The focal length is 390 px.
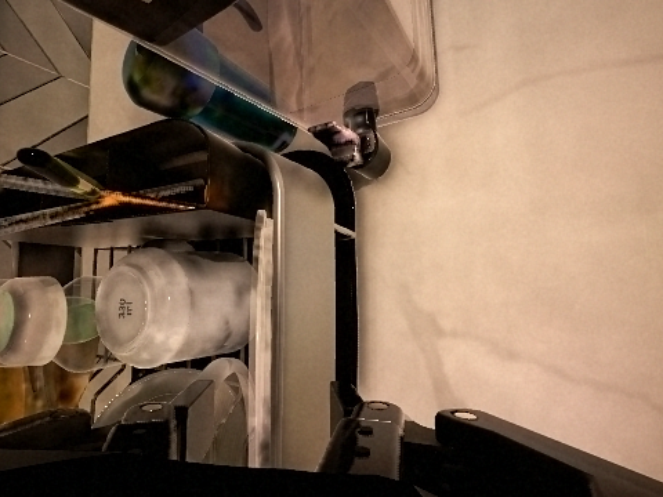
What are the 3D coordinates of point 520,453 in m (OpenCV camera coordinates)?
(0.034, 0.038, 0.075)

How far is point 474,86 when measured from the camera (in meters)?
0.293

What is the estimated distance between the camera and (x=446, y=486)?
0.087 metres

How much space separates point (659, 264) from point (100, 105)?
0.638 meters

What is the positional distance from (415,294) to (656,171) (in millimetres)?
157

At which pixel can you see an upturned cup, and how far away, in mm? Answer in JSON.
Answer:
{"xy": [163, 312], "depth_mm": 219}

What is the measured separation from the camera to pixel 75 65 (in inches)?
21.02

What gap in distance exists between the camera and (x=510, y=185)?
277 millimetres

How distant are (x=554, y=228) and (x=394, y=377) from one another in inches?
5.96

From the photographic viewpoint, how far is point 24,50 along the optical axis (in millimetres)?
475

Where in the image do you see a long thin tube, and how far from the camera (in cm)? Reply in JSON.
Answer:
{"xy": [43, 217], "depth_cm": 19.4}

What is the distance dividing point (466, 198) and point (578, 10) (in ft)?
0.438

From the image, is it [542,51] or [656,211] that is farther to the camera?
[542,51]

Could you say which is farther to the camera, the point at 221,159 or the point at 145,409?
the point at 221,159

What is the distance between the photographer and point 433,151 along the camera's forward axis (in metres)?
0.303

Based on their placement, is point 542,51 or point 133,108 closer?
point 542,51

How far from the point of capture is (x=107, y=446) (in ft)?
0.197

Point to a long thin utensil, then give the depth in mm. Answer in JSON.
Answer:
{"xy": [166, 206], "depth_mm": 241}

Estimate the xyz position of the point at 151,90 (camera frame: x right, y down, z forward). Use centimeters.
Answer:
(-11.6, -10.1, 23.9)

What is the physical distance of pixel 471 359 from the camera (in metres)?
0.280
